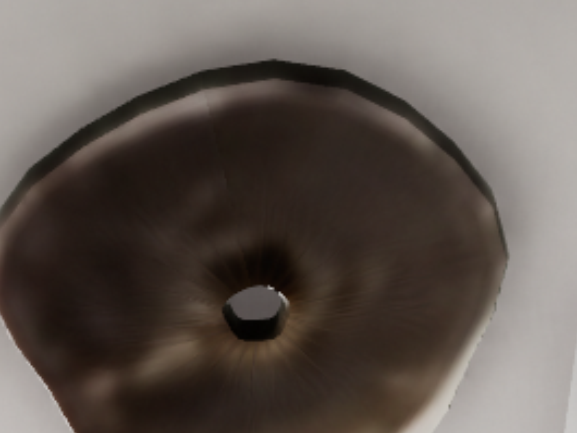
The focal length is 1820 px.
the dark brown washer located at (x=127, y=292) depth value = 12 centimeters
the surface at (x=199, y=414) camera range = 12 centimeters
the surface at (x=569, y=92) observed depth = 11 centimeters
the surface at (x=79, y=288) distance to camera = 12 centimeters
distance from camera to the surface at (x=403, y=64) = 11 centimeters
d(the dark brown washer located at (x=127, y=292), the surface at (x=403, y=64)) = 2 centimeters
